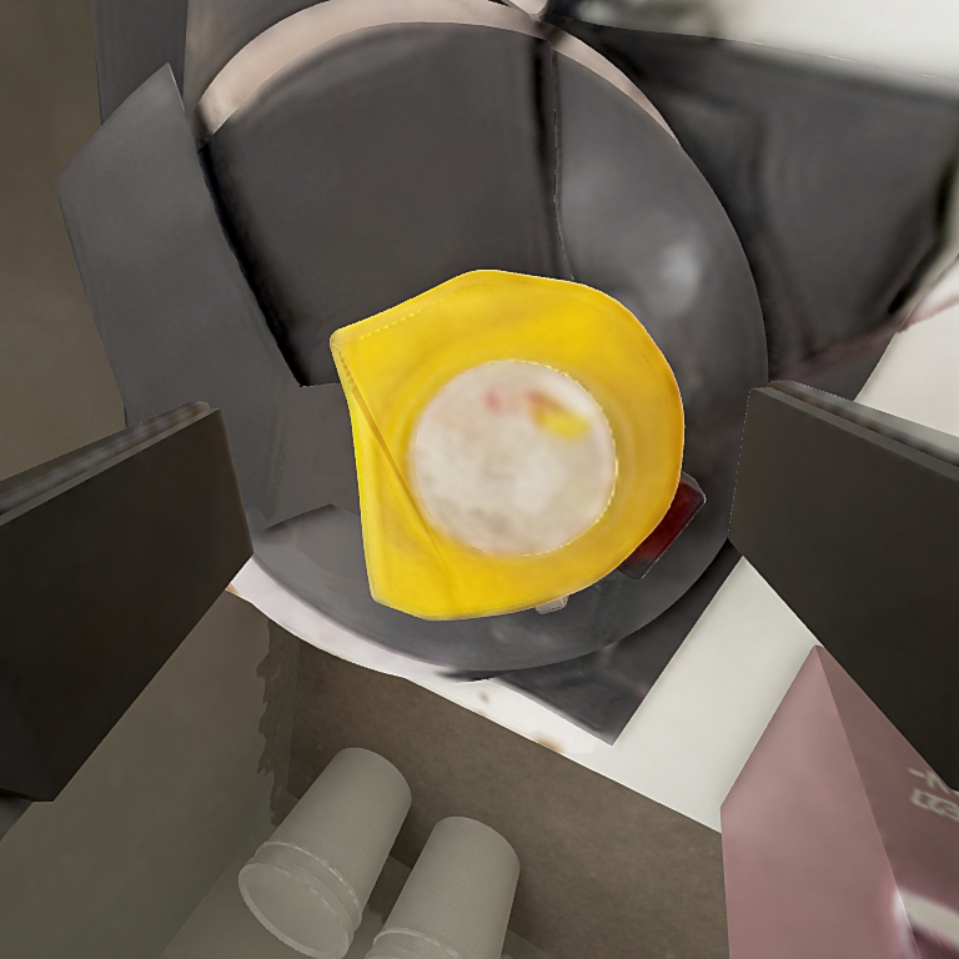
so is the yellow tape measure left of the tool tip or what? No.
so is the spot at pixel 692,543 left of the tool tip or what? No.
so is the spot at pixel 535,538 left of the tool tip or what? No.
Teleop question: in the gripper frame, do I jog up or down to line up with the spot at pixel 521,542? Down.
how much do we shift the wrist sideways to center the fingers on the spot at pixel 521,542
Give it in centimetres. Right by 0.9 centimeters.
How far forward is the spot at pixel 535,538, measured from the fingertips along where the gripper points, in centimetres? 2.9 centimeters.
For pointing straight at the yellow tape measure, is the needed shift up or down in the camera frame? Down.
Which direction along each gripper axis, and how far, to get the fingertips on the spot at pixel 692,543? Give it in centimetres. Right by 6.4 centimeters, down by 4.6 centimeters, forward by 5.9 centimeters.
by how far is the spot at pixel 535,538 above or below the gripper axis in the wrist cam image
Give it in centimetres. Down by 2.8 centimeters.
